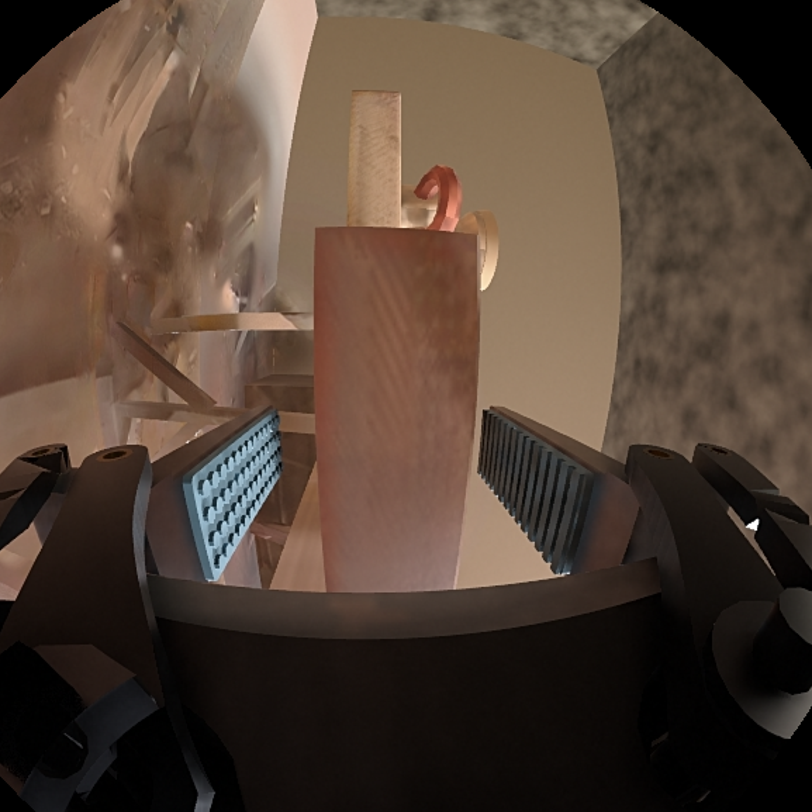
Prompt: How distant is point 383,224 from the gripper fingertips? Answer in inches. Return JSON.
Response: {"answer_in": 8.9}

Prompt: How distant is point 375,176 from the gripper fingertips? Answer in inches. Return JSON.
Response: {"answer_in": 10.0}

